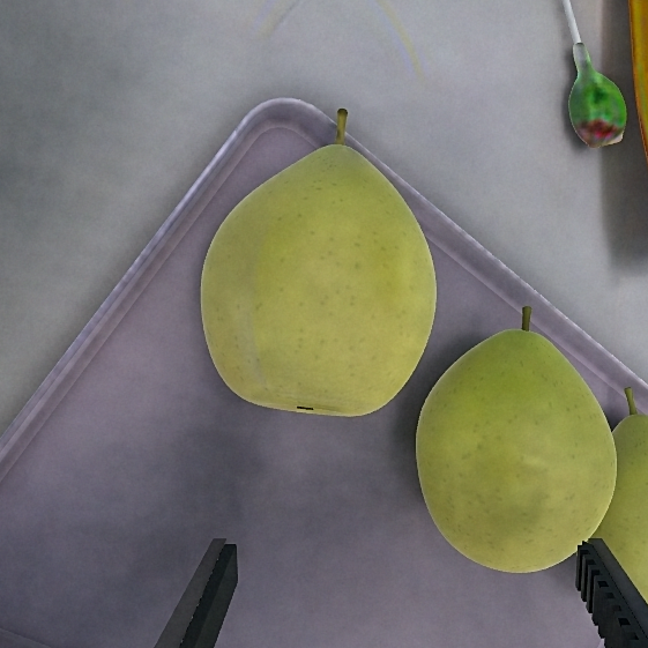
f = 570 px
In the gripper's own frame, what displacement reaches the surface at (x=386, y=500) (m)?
0.005 metres to the left / 0.032 metres down / 0.085 metres forward
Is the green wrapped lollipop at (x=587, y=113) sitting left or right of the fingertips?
Right
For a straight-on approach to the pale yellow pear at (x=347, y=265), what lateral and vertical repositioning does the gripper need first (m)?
0.016 metres to the left / 0.079 metres up
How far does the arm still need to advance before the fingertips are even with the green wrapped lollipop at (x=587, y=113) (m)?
Roughly 0.128 metres
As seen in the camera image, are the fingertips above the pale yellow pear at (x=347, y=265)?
No
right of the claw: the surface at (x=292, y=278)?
No
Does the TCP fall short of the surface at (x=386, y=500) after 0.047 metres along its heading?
Yes
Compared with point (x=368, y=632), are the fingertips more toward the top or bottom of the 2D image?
Top
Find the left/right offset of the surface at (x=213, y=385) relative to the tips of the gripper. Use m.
0.070 metres to the left
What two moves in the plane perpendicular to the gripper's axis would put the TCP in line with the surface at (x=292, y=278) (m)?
0.030 metres to the left / 0.076 metres up
